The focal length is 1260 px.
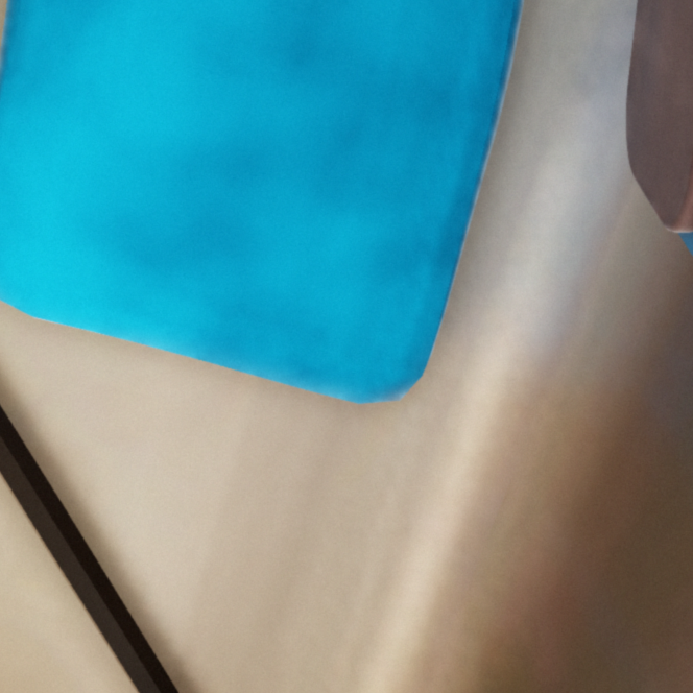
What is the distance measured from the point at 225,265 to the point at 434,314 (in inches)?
1.33

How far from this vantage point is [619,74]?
0.20 metres

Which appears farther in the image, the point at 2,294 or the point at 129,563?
the point at 129,563

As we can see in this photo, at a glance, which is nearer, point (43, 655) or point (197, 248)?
point (197, 248)

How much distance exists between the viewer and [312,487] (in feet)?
0.79

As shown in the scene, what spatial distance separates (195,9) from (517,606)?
0.12 meters

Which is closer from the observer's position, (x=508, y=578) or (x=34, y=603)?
(x=508, y=578)

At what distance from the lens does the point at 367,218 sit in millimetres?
190

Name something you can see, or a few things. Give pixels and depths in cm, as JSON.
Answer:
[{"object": "dark chopstick", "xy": [142, 675], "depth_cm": 24.5}]

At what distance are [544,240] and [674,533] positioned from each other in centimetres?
5.7

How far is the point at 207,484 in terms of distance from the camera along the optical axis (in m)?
0.24

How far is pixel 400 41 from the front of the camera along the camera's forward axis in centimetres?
17.9

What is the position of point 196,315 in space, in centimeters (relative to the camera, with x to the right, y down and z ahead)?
(-2.3, -0.5, 19.6)

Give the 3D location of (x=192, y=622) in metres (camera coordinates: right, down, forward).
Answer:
(-0.031, 0.056, 0.252)

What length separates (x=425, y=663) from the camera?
0.24 meters

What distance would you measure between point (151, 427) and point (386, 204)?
0.230ft

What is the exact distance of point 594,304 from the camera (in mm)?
209

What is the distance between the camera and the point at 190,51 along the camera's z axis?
0.18 metres
